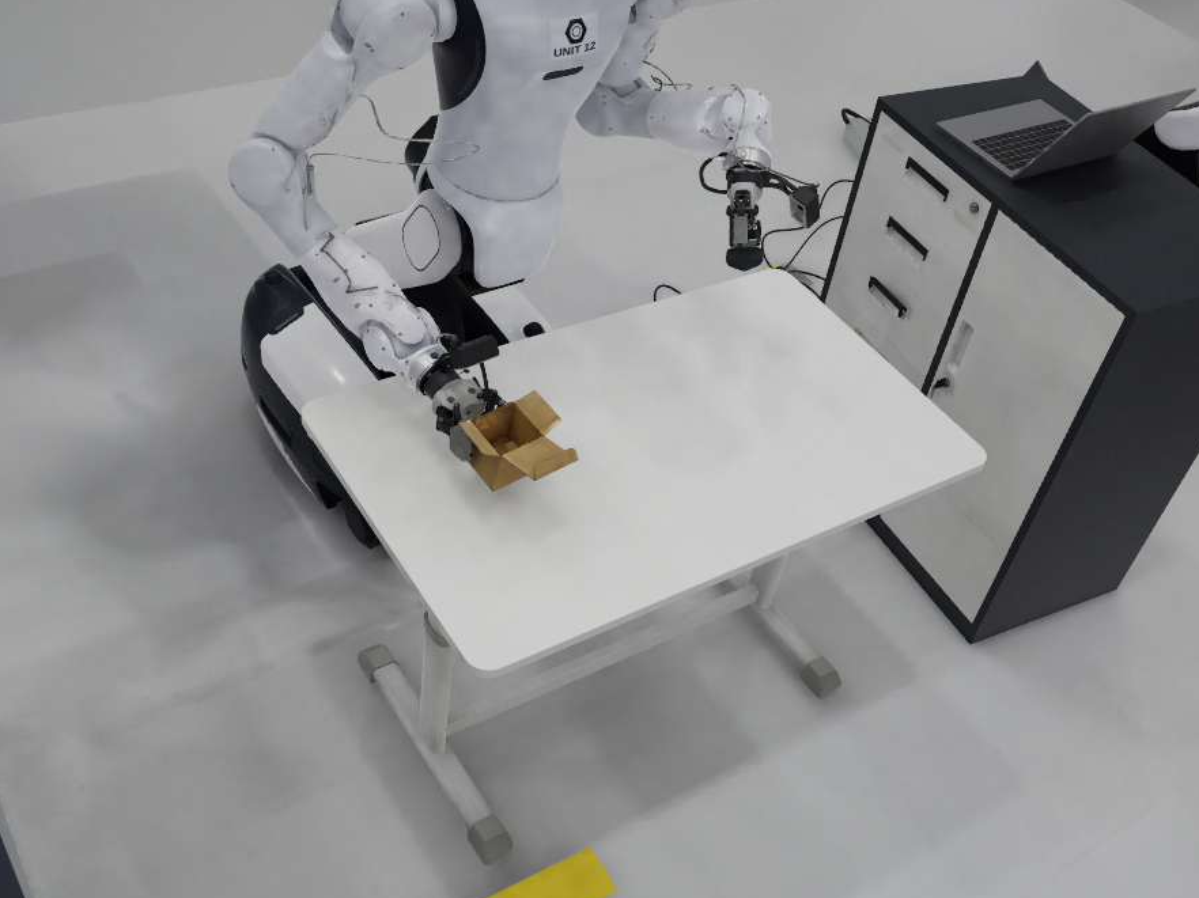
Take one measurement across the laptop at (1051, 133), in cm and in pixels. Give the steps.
Actual span ~ 38.0 cm
Opposite edges: (969, 152), (1175, 106)
Span in pixels = sqrt((1175 - 969)**2 + (152 - 106)**2) = 211 px
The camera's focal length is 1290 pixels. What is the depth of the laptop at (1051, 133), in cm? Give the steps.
Distance = focal length * actual span / span in pixels = 1290 * 38.0 / 211 = 232.3 cm
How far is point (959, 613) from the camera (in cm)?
279.4
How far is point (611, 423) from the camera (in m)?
2.12
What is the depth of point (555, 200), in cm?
222.5
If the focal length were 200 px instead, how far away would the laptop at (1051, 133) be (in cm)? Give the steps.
Distance = focal length * actual span / span in pixels = 200 * 38.0 / 211 = 36.0 cm
